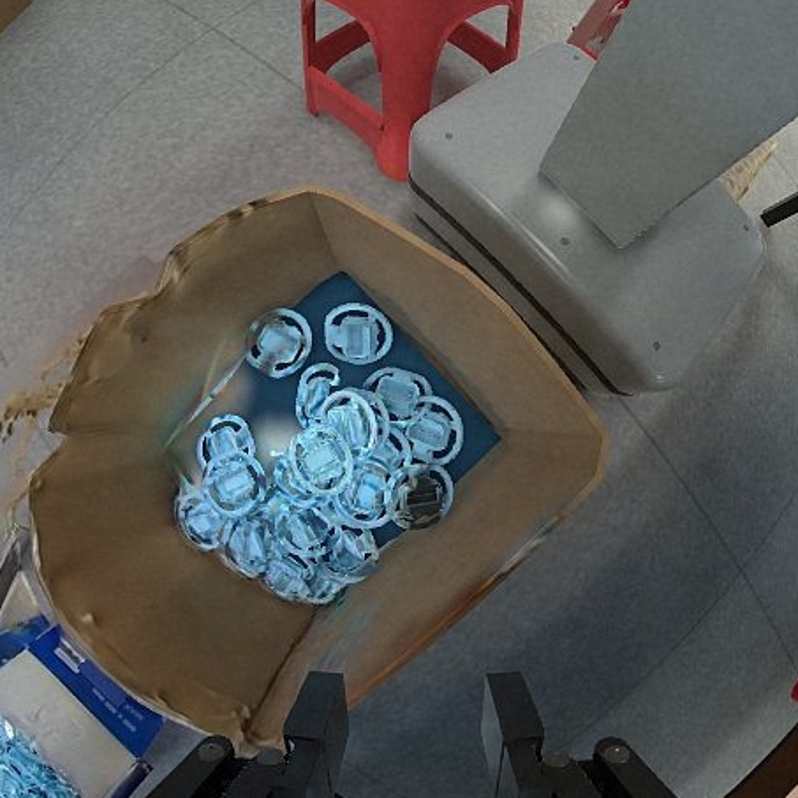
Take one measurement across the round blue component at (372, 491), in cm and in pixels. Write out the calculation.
Physical span ~ 10.5 cm
Edges: (349, 523), (391, 465)
Span in pixels = sqrt((391 - 349)**2 + (523 - 465)**2) = 72 px
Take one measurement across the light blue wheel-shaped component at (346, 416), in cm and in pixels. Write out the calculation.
Physical span ~ 10.2 cm
Edges: (329, 395), (373, 449)
Span in pixels = sqrt((373 - 329)**2 + (449 - 395)**2) = 70 px
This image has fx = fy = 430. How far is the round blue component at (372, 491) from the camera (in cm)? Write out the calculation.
Depth = focal length * physical span / span in pixels = 430 * 10.5 / 72 = 62.7 cm
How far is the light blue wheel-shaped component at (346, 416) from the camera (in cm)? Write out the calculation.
Depth = focal length * physical span / span in pixels = 430 * 10.2 / 70 = 62.7 cm
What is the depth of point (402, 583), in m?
0.525
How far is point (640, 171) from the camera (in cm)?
36.3
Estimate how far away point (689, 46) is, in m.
0.203
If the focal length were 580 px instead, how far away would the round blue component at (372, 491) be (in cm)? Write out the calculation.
Depth = focal length * physical span / span in pixels = 580 * 10.5 / 72 = 84.6 cm
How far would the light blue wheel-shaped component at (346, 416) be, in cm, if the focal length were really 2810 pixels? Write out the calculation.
Depth = focal length * physical span / span in pixels = 2810 * 10.2 / 70 = 409.5 cm
